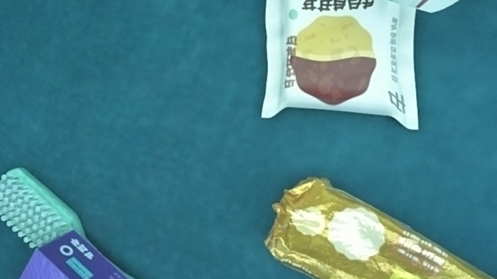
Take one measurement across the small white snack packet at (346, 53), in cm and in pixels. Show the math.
Actual size ≈ 9.1 cm
Edges: (267, 47), (412, 59)
Size in pixels = √((412 - 267)² + (59 - 47)²) = 145 px
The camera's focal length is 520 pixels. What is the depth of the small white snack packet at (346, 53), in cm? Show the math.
Distance = focal length · actual size / size in pixels = 520 · 9.1 / 145 = 32.6 cm
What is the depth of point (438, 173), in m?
0.32
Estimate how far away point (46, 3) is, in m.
0.40
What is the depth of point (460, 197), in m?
0.32
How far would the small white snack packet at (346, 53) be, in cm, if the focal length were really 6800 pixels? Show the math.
Distance = focal length · actual size / size in pixels = 6800 · 9.1 / 145 = 426.8 cm
